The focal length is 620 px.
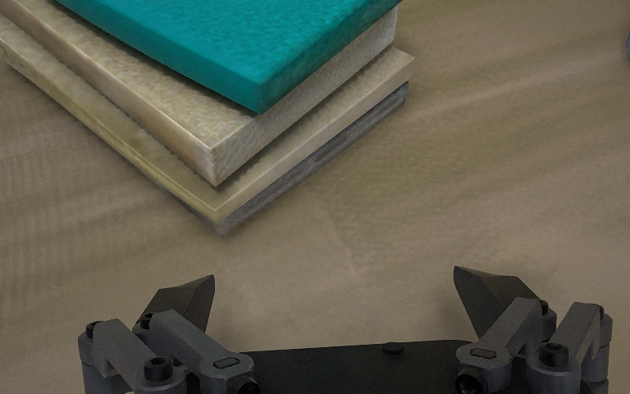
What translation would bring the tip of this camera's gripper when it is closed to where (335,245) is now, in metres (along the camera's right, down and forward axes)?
(0.003, -0.006, 0.061)

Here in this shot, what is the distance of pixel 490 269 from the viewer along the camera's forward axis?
29.3cm

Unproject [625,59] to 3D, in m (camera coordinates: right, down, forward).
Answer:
(0.199, -0.088, 0.397)

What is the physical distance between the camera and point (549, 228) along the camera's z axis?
1.016ft

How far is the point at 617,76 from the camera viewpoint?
0.386 m

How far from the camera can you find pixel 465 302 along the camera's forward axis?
0.703 feet

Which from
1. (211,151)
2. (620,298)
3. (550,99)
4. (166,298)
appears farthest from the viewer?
(550,99)

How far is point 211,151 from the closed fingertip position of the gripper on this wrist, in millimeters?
68

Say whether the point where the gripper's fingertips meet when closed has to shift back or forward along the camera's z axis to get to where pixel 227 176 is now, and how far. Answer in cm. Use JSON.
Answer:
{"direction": "forward", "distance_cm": 3.0}

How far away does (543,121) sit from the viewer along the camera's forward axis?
35.8cm

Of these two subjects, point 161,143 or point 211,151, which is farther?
point 161,143

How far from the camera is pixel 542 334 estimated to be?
0.158 m

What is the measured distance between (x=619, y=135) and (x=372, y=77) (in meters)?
0.150

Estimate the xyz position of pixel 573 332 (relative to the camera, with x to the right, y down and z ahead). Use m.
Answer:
(0.056, 0.029, 0.133)

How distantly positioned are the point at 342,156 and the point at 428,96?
7.3cm

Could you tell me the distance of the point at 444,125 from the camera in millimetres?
353

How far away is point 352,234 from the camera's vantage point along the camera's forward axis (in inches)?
11.93

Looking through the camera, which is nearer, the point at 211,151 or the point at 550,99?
the point at 211,151

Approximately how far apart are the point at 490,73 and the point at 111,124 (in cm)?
22.8

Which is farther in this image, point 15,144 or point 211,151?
point 15,144

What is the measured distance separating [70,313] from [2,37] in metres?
0.156

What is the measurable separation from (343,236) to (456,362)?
0.583 ft

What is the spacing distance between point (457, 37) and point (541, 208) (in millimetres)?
143

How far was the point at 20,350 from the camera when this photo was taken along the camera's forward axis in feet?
0.851

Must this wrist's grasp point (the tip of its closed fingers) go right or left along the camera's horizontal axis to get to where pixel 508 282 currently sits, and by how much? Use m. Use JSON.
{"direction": "right", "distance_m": 0.052}

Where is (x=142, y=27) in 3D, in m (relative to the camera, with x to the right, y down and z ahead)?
(-0.072, -0.071, 0.257)

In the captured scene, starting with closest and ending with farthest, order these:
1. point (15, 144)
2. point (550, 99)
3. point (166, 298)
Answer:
point (166, 298)
point (15, 144)
point (550, 99)
